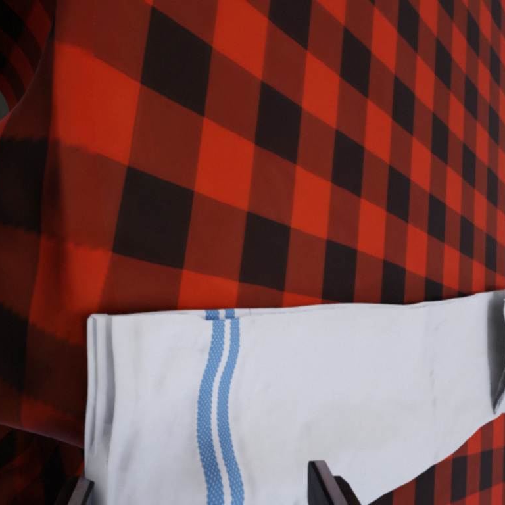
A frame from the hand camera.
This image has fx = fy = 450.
Determine the lateral and vertical displacement of the end effector required to align it with the surface at x=382, y=194 in the gripper's frame. Answer: 0.147 m to the right, 0.129 m up
In the left-right direction, how far is the surface at x=231, y=452 from the fingers? Answer: 0.015 m to the right
How far does the surface at x=411, y=432 sit to either side of the jaws? Answer: 0.169 m to the right
Advance the TCP 0.07 m along its approach direction: would it remain short of the surface at x=382, y=194? Answer: yes
